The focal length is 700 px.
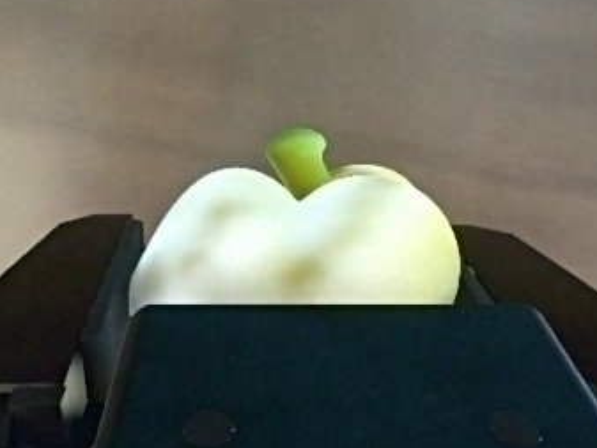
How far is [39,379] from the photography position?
7.3cm

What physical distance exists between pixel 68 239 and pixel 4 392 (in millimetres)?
33

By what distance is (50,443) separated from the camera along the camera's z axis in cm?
7.3

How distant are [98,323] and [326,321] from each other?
0.147 ft

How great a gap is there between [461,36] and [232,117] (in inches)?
2.06

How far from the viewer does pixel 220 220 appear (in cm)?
9.2

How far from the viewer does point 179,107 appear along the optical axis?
152mm

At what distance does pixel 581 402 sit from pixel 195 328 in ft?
0.075

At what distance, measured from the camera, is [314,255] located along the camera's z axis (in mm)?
91

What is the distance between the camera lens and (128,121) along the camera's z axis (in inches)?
6.01

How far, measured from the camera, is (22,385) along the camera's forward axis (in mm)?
73

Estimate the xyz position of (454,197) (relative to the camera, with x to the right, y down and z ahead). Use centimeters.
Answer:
(3.6, -0.6, 16.5)

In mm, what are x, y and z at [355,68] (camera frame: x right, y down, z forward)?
(12, -34, 152)

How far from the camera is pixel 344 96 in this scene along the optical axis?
6.06 inches

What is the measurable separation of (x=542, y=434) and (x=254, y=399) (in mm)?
15

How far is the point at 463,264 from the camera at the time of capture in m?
0.101

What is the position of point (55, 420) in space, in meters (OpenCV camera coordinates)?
(-0.025, 0.020, 0.072)
